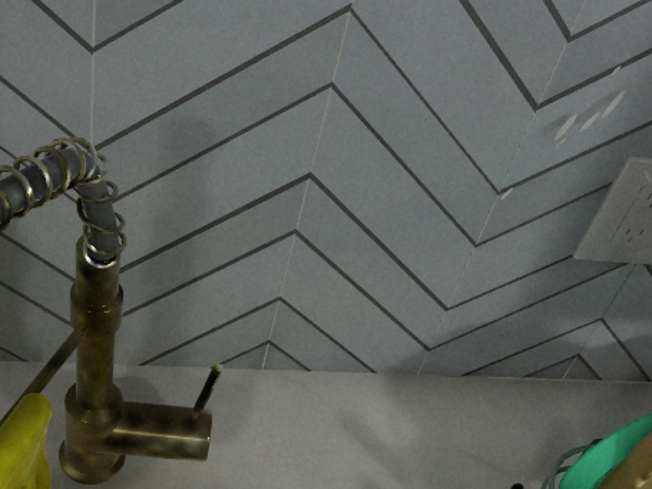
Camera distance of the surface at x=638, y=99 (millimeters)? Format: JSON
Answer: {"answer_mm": 743}
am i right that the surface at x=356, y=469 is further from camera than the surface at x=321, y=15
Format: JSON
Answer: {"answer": true}
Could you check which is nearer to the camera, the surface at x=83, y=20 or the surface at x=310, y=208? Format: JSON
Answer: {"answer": "surface at x=83, y=20"}
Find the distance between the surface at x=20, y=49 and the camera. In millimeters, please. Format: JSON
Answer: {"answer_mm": 682}
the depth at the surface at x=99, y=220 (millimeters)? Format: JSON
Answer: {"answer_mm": 631}
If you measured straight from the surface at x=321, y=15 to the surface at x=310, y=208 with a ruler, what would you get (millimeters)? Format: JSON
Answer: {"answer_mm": 177}
